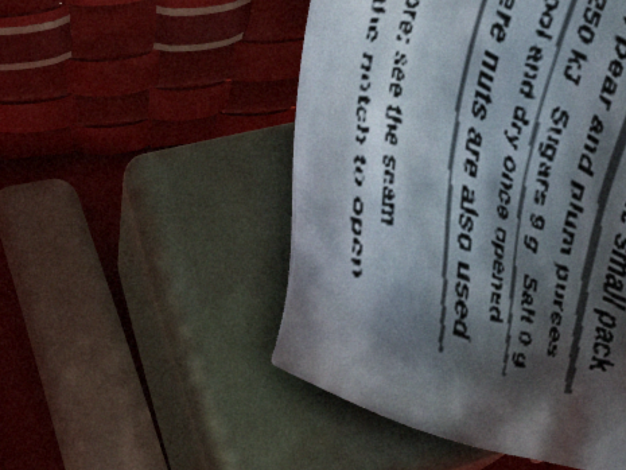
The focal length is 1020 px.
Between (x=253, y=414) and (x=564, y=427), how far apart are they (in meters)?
0.050

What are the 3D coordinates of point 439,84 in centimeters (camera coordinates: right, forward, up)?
(2.0, 16.1, 2.3)

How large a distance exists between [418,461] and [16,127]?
0.361 feet

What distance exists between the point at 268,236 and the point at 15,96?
0.062m

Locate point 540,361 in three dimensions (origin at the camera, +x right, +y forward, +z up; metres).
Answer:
(0.035, 0.156, -0.020)

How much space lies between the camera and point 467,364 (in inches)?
6.08

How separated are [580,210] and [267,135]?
6.0cm

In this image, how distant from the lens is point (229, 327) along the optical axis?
171 millimetres

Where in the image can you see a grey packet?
(548,159)

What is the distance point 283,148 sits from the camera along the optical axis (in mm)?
187

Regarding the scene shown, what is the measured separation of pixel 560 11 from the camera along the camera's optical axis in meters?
0.161

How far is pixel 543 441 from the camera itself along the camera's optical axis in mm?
156

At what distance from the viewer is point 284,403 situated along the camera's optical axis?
167 millimetres

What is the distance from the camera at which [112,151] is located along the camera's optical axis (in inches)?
9.21

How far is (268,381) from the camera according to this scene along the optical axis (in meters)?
0.168

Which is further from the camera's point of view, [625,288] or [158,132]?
[158,132]
